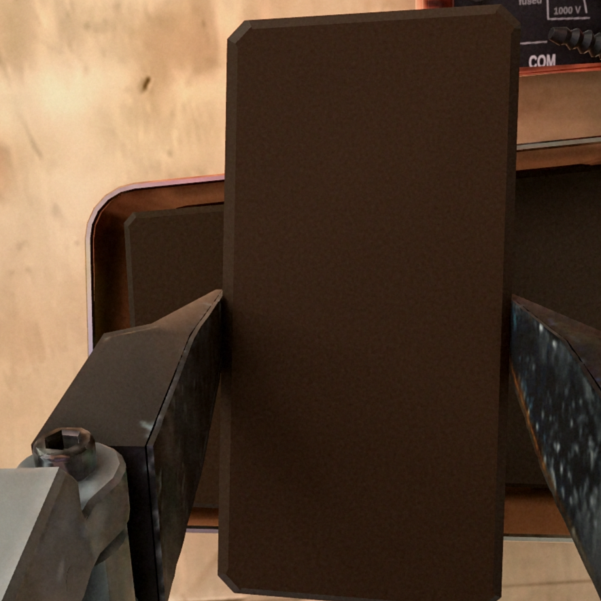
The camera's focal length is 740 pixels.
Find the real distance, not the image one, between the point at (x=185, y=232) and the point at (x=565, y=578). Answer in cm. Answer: 21.9 cm.
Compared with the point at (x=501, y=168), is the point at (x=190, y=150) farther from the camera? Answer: Yes.
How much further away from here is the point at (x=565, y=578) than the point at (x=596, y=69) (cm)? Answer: 5.4 cm.
